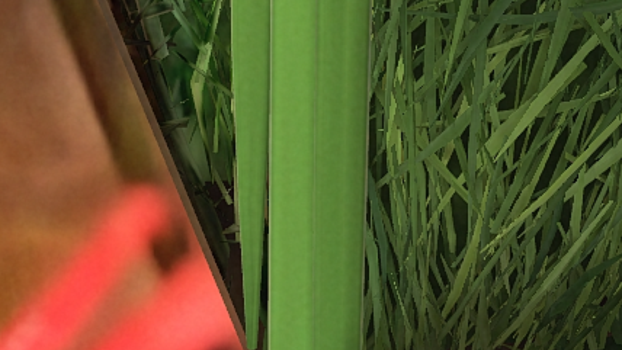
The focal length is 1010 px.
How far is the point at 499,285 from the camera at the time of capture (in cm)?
51.5

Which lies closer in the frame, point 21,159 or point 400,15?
point 21,159

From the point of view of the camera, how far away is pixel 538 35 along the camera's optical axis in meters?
0.452

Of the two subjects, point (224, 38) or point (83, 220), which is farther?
point (224, 38)

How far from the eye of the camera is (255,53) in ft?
0.369

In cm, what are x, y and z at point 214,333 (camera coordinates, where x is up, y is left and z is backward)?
(-4.3, 2.6, -27.6)

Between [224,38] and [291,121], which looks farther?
[224,38]

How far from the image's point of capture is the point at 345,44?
4.34 inches

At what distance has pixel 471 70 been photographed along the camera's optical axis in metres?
0.457

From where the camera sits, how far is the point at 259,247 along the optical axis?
118 millimetres

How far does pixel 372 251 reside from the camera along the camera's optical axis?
49.1 cm

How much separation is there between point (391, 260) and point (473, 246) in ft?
0.133

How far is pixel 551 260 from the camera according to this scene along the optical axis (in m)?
0.503

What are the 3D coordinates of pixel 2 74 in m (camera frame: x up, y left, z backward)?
(0.026, 0.079, -0.257)

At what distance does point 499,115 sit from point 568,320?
142 mm

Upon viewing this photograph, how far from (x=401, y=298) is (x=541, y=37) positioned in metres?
0.145

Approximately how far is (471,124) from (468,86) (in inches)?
0.71

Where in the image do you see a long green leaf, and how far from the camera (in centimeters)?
(305, 42), 11.1 centimeters
